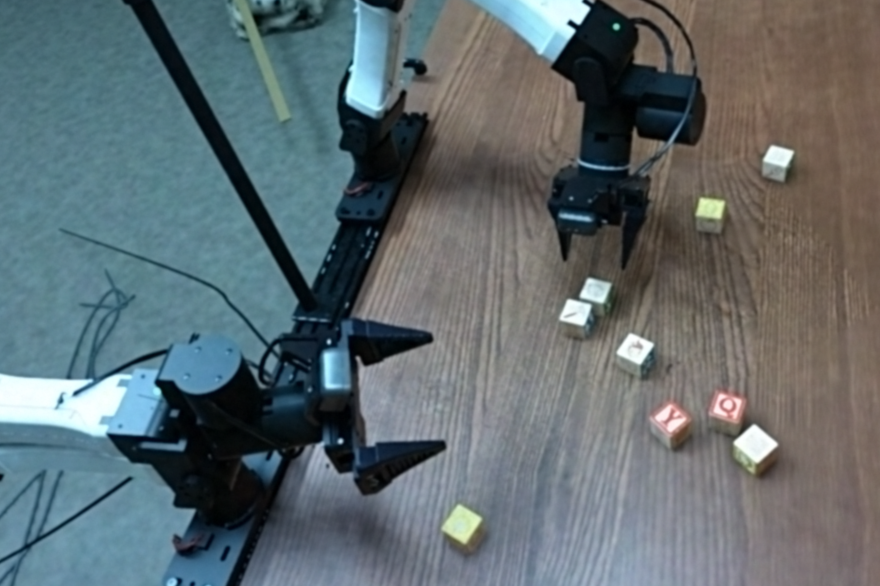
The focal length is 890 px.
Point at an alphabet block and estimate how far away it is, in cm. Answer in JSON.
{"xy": [722, 410], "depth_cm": 90.5}
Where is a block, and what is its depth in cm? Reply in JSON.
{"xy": [639, 355], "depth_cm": 96.8}
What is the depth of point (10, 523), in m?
1.855
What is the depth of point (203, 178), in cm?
253.1
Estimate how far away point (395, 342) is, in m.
0.848
